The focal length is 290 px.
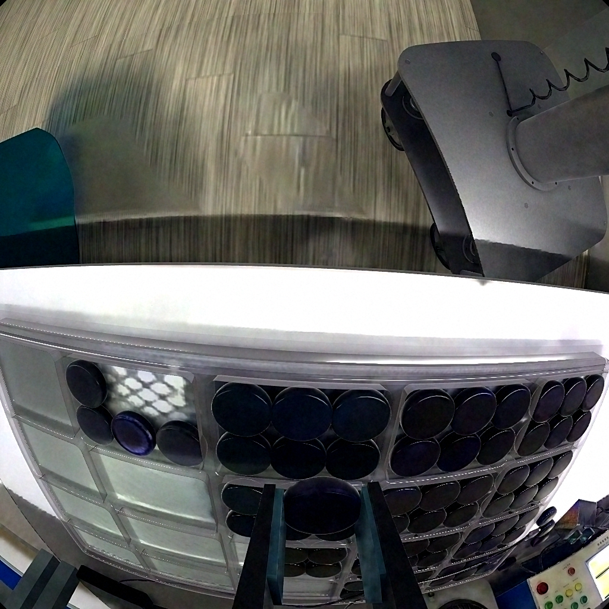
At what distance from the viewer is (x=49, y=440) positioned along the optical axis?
6.31 inches

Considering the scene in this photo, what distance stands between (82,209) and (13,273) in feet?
3.485

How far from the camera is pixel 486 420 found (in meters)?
0.141

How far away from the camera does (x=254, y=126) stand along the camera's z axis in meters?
0.847

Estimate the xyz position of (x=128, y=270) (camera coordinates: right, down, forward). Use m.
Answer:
(-0.101, -0.019, 0.147)

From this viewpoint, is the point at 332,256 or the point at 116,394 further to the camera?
the point at 332,256

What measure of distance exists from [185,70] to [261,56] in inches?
11.51

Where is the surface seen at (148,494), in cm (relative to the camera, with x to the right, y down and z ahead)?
(-11.8, 14.3, 16.7)

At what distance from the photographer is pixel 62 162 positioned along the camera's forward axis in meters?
0.839

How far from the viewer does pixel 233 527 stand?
16.0 cm

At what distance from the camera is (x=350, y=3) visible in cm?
71.5

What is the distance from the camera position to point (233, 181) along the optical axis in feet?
2.917

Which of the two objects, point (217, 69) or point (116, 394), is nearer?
point (116, 394)

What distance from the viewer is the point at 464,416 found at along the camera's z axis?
14.0cm

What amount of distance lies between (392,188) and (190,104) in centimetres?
77.4

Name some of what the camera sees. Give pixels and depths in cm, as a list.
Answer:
- black elongated block (144,596): 24.8 cm

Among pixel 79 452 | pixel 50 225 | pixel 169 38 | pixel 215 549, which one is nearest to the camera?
pixel 79 452

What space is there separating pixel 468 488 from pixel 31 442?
0.364m
